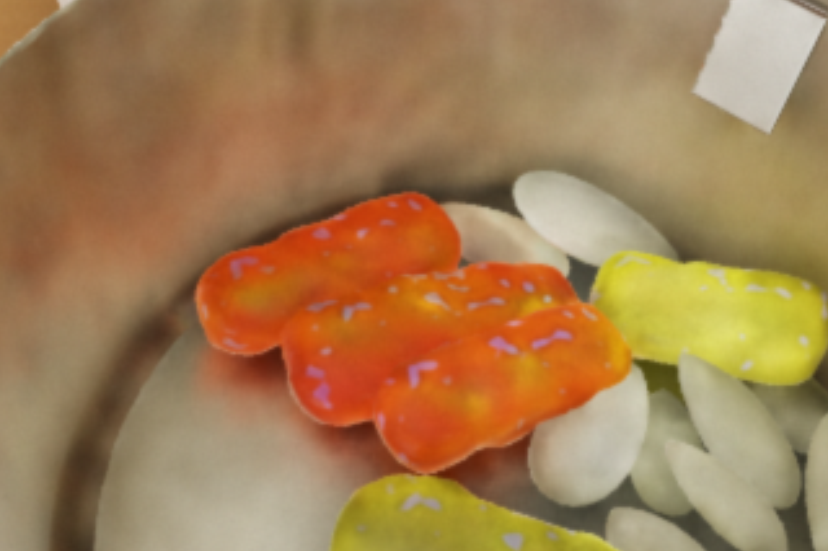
Q: How long is it, the pumpkin seed seen at x=777, y=474?
A. 33 mm B. 17 mm C. 65 mm D. 127 mm
A: B
Q: What is the direct line distance between the yellow-green jelly sweet seen at x=407, y=541 and the pumpkin seed seen at x=777, y=474?
A. 11 mm B. 17 mm C. 25 mm D. 38 mm
A: D
Q: For this image, determine the depth of the orange jelly sweet seen at x=348, y=358.
A. 150 mm B. 217 mm C. 71 mm D. 103 mm
A: D
